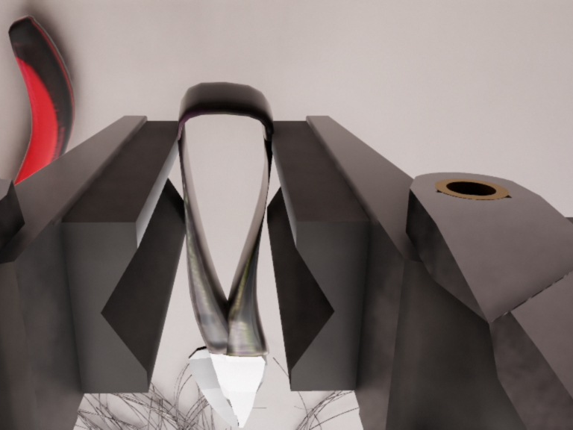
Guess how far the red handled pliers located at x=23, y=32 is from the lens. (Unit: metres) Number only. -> 0.133
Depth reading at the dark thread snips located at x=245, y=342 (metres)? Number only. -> 0.129
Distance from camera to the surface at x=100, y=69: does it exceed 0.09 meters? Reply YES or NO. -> YES
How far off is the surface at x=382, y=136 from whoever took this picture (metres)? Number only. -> 0.170
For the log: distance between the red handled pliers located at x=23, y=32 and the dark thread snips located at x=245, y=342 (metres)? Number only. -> 0.095
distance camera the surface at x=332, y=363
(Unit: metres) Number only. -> 0.062
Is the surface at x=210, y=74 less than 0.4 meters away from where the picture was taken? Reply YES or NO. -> YES
